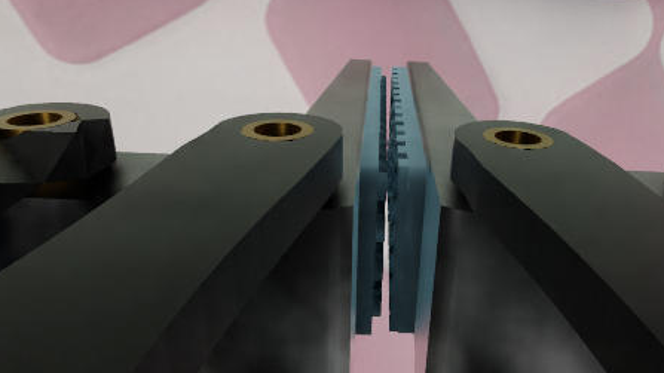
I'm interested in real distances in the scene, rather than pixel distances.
* **measured distance pixel column 486, row 333 to pixel column 205, row 251:** 29 mm
* **distance between pixel column 642, row 223 and pixel column 523, row 199:** 7 mm
* **pixel column 315, row 300 camera distance:** 45 mm
* **distance camera to pixel column 642, row 223:** 30 mm
* **pixel column 410, row 183 z-depth:** 56 mm
* **sensor-to-pixel column 205, row 251 distance:** 27 mm
* **pixel column 523, row 199 distance from viewpoint:** 33 mm
